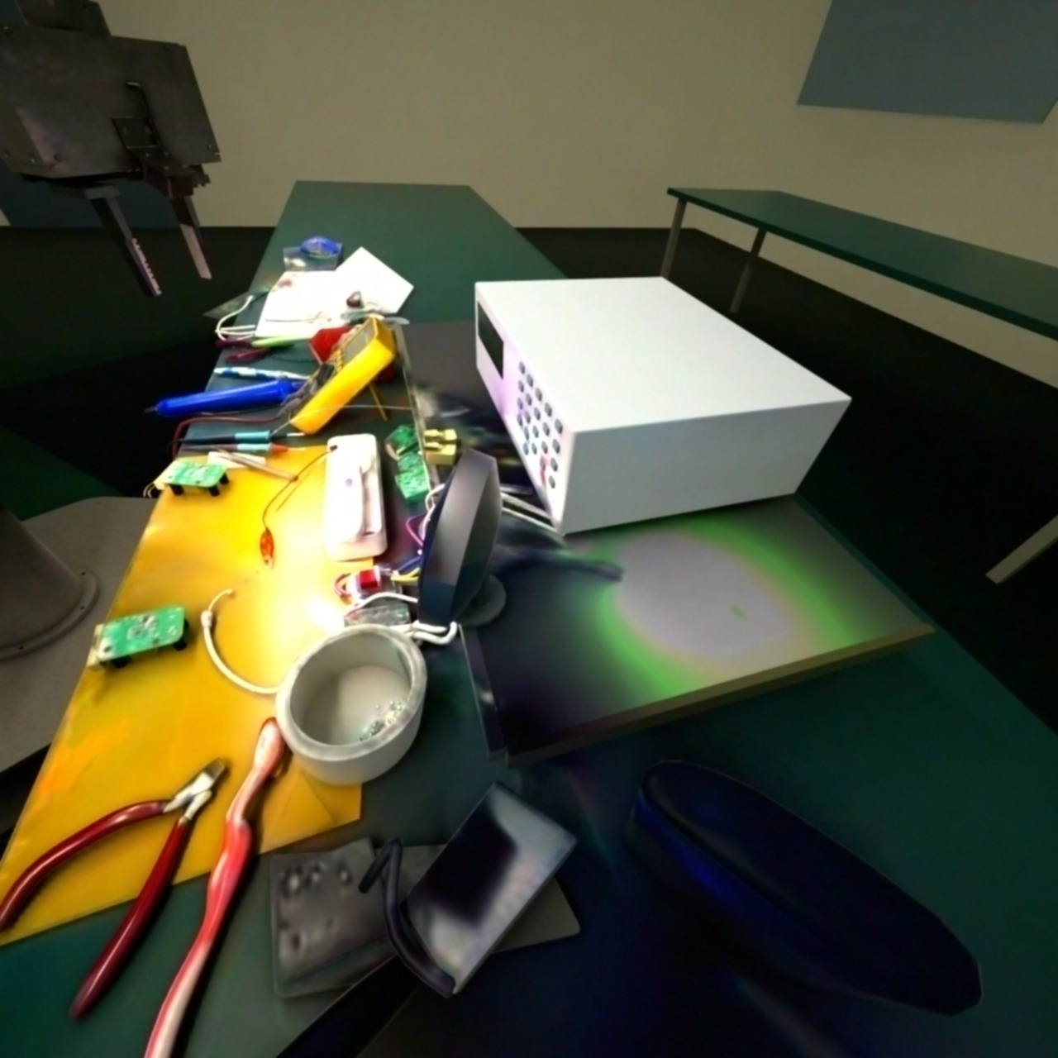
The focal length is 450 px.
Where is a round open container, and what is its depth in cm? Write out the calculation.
Pixel: (327, 726)
Endpoints: (314, 642), (398, 760)
Span in the image = sqrt((398 - 314)^2 + (760 - 642)^2) = 145 px
True span ≈ 10.8 cm
Distance from the camera = focal length * true span / span in the image = 450 * 10.8 / 145 = 33.5 cm
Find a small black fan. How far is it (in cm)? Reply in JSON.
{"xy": [459, 531], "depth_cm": 24.7}
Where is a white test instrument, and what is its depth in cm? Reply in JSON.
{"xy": [726, 426], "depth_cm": 35.3}
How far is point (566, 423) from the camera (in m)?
0.323
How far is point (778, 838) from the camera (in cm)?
23.1
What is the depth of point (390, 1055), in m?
0.245
